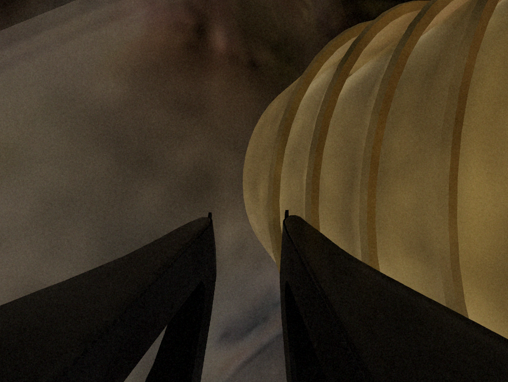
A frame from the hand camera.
In the gripper's frame, the point at (262, 23) sits relative to its pointing line, up or down, at 5 cm up.
The lateral correction needed for the point at (219, 268) is to the left.
The gap from the gripper tips to the point at (231, 124) is around 6 cm.
In the gripper's forward direction, the gap from the tips to the point at (219, 268) measures 4 cm.
